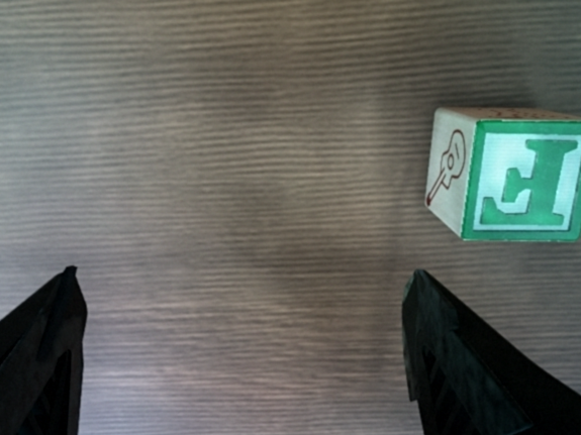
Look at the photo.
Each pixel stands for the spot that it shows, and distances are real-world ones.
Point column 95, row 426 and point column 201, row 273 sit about 7.0 cm from each other.
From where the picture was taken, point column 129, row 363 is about 17.3 cm away.
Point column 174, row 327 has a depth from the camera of 17.0 cm.
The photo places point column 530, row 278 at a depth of 17.2 cm.
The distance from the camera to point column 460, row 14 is 14.7 cm.
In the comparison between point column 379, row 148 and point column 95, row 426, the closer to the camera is point column 379, row 148.
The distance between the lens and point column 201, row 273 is 16.5 cm.
